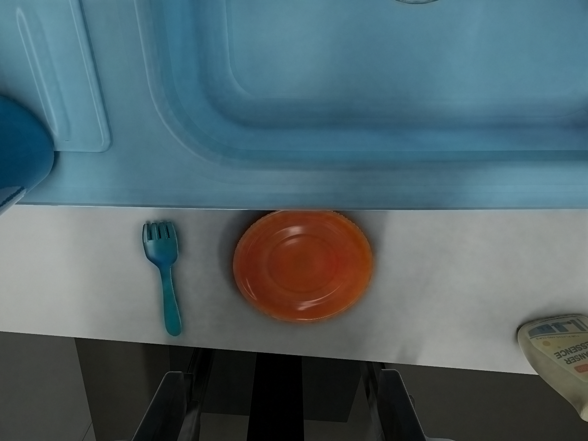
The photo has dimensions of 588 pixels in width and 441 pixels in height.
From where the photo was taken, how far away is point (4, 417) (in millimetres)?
884

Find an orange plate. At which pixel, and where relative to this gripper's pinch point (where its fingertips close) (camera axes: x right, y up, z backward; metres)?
(308, 273), offset (0.015, 0.023, -0.118)

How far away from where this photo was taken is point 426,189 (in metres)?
0.130

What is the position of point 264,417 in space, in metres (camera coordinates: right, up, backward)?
(-0.038, -0.250, -0.447)

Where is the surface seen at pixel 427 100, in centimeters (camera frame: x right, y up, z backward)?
(6.4, 5.8, -17.0)

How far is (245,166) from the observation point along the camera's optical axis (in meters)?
0.126

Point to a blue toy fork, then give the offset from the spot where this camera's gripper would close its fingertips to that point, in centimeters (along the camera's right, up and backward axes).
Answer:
(165,251), offset (-8.6, 4.1, -10.4)

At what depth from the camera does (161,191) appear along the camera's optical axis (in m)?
0.129

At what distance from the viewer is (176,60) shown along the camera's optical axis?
12.8 centimetres

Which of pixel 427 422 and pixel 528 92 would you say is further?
pixel 427 422

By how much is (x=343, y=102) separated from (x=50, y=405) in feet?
4.433

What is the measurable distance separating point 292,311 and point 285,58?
7.31 inches

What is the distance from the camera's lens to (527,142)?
0.481ft

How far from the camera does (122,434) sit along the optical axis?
4.681 feet

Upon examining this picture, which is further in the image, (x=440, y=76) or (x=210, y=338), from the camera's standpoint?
(x=210, y=338)

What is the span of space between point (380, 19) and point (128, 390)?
1.502 meters

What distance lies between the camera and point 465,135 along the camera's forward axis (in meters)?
0.155

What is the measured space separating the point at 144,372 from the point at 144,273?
1.191 meters

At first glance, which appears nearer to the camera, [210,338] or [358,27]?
[358,27]
